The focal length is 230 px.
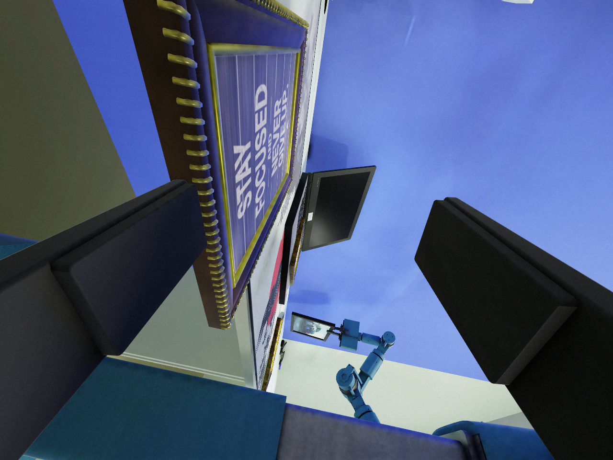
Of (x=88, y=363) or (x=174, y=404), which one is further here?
(x=174, y=404)

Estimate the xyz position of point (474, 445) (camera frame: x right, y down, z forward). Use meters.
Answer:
(0.301, 0.385, 0.409)

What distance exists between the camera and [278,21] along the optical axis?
147 millimetres

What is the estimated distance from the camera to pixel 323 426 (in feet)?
1.349

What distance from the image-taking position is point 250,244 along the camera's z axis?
203 millimetres

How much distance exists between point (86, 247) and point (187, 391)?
0.509m

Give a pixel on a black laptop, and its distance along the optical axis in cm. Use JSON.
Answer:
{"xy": [332, 212], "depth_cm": 80.4}

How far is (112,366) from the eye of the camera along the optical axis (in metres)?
0.428

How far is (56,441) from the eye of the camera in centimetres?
34.9

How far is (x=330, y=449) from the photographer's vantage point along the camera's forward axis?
38.9 cm

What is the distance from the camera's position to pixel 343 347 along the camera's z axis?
3.862 feet

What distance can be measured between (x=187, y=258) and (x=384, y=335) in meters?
1.242

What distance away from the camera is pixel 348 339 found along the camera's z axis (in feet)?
3.885

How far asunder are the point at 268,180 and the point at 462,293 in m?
0.197

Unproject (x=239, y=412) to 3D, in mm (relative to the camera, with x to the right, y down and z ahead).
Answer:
(-118, 322, 403)

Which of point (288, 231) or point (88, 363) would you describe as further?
point (288, 231)

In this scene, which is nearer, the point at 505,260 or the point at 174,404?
the point at 505,260

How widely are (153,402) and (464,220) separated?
549 mm
